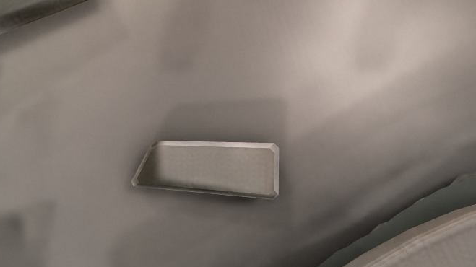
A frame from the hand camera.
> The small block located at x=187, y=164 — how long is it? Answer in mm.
around 55 millimetres
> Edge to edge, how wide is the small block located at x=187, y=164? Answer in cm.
around 2 centimetres
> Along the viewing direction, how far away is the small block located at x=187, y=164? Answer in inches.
around 5 inches
